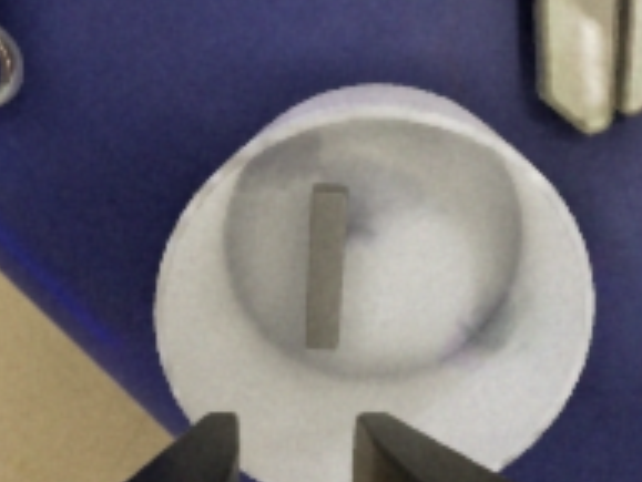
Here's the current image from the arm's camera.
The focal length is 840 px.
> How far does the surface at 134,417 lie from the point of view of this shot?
99.6 centimeters
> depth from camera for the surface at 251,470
13.7 centimeters
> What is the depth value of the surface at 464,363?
16.9 centimeters
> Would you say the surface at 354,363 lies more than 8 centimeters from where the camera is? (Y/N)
Y
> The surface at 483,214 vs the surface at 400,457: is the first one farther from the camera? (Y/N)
Y
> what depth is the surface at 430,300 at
17.3 centimeters
